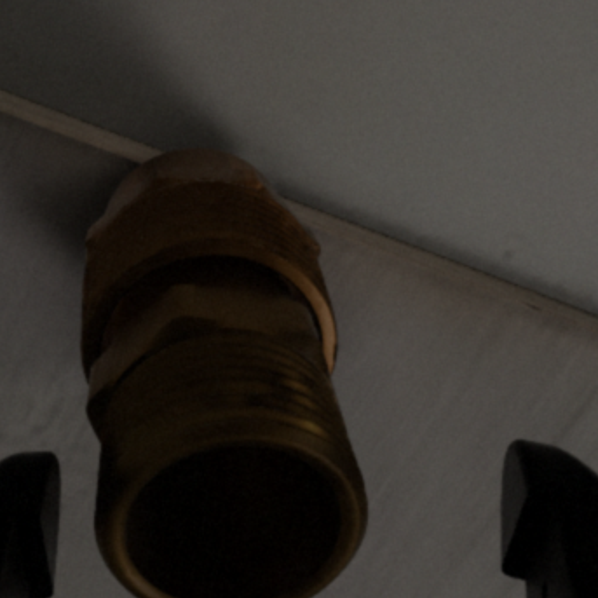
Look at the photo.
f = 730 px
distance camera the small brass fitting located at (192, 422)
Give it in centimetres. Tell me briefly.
The depth of the small brass fitting located at (192, 422) is 6.2 centimeters.
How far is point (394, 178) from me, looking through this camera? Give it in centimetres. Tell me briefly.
The camera sees point (394, 178) at a depth of 13.5 centimeters.
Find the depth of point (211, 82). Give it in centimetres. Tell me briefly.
Point (211, 82) is at a depth of 12.0 centimeters.
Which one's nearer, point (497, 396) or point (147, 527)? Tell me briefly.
Checking point (497, 396) against point (147, 527), the one with less depth is point (147, 527).
